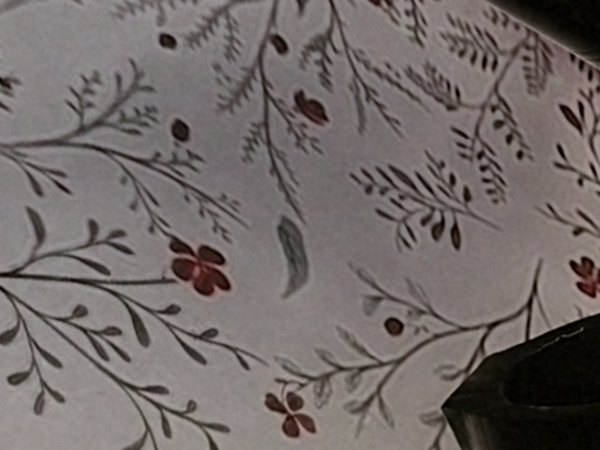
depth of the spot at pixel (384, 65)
0.755 meters.
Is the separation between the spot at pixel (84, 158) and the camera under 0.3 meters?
No.
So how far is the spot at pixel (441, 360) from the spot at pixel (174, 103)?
0.101 meters.
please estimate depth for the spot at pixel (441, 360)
0.668 meters.
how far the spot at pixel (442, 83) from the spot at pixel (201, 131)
0.124 meters.
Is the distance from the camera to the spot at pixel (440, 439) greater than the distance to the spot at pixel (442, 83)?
No.
